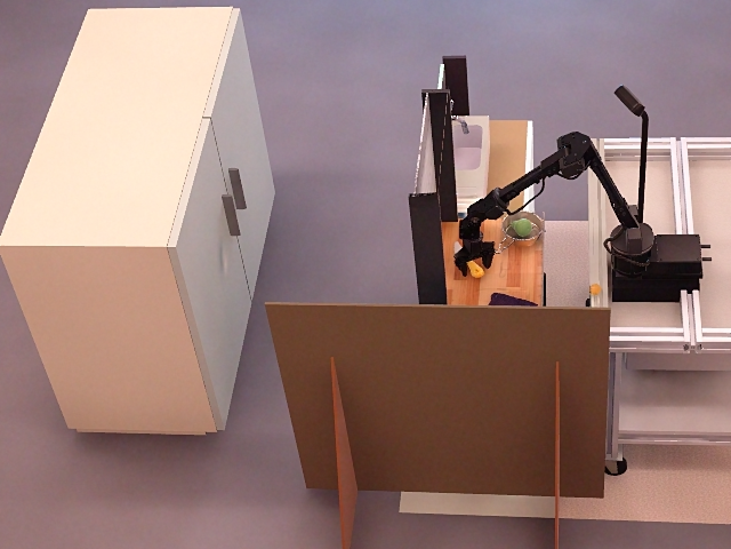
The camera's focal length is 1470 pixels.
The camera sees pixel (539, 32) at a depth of 4.76 metres.
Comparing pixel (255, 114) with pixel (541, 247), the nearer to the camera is pixel (541, 247).
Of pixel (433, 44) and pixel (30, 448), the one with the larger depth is pixel (433, 44).
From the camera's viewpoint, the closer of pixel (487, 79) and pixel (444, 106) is pixel (444, 106).
